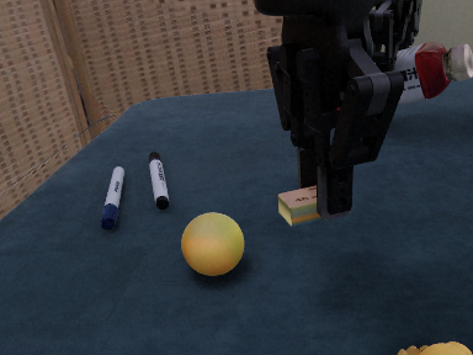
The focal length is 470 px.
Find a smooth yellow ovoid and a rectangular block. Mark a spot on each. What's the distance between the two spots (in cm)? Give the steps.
Smooth yellow ovoid: pixel (212, 247), depth ≈ 35.3 cm
Rectangular block: pixel (292, 207), depth ≈ 30.0 cm
Gap across the image ≈ 6.3 cm
Depth gap = 35.3 - 30.0 = 5.3 cm
Distance = sqrt(gap across the image^2 + depth gap^2) = sqrt(6.3^2 + 5.3^2) = 8.2 cm
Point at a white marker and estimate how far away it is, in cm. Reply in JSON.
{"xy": [158, 190], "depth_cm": 49.9}
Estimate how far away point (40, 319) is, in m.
0.355
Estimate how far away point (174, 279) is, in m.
0.380
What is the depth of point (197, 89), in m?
0.980
